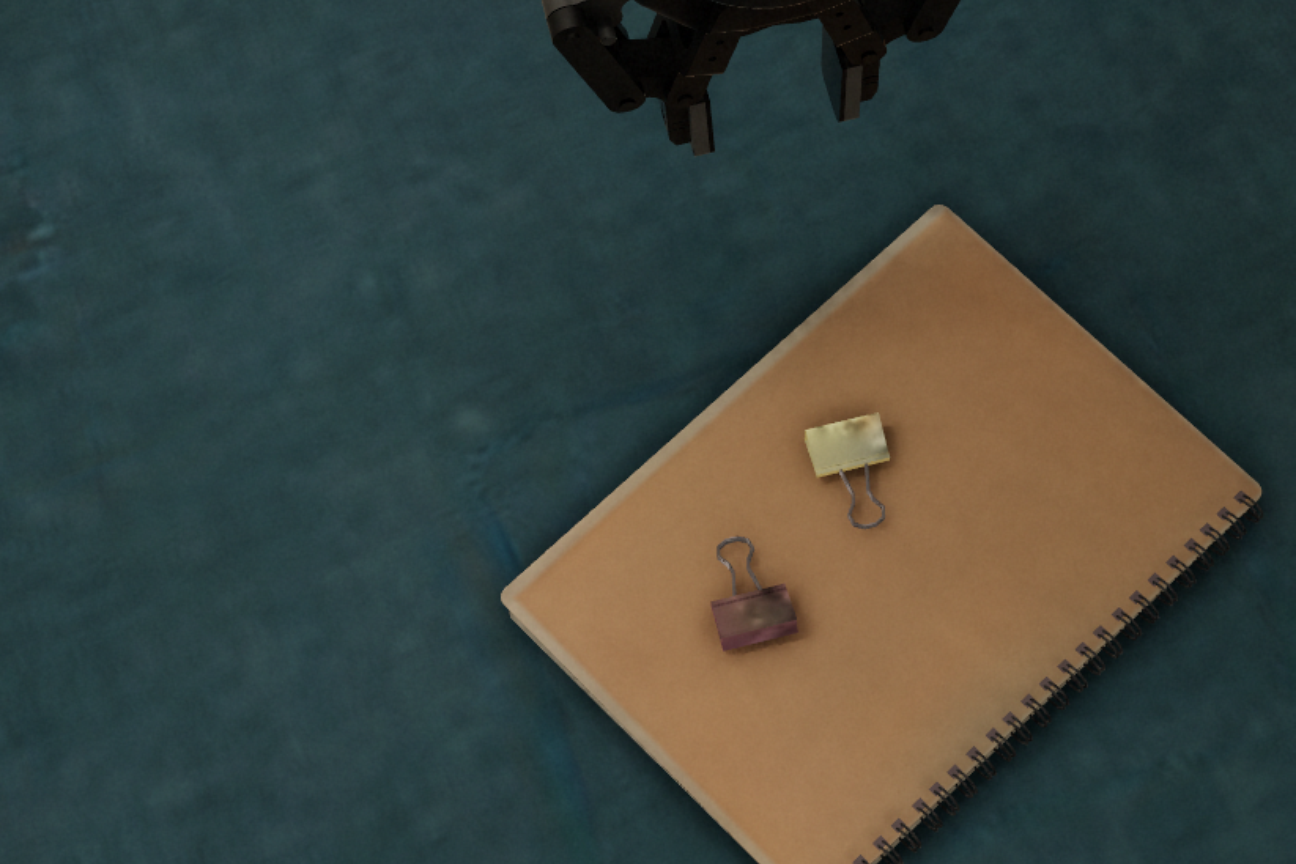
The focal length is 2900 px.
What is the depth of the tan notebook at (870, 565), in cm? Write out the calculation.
Actual size: about 20.7 cm
Edge pixels: (661, 767), (1100, 344)
Apparent size = sqrt((1100 - 661)^2 + (767 - 344)^2) = 610 px
Distance from the camera = focal length * actual size / apparent size = 2900 * 20.7 / 610 = 98.4 cm
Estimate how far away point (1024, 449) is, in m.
0.964
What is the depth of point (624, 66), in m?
0.874
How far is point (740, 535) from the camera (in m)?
0.958
